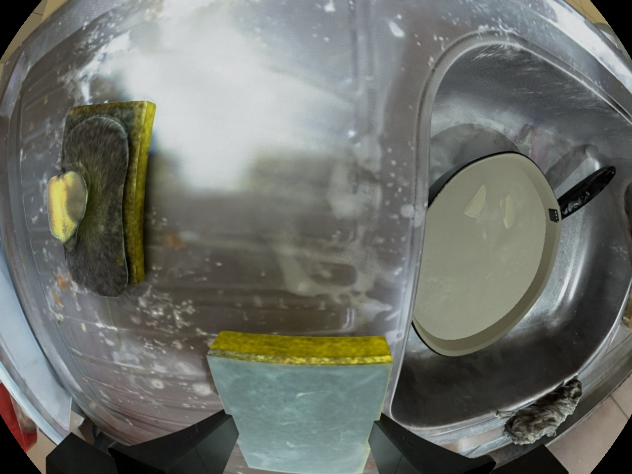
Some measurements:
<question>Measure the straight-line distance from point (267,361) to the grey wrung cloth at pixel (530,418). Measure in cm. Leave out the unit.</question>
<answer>32.6</answer>
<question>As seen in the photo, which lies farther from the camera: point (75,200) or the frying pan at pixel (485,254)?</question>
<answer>frying pan at pixel (485,254)</answer>
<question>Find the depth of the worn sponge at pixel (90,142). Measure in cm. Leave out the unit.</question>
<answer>8.9</answer>
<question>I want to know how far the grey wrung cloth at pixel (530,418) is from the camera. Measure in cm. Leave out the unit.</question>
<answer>15.9</answer>
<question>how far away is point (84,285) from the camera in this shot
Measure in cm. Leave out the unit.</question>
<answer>11.2</answer>
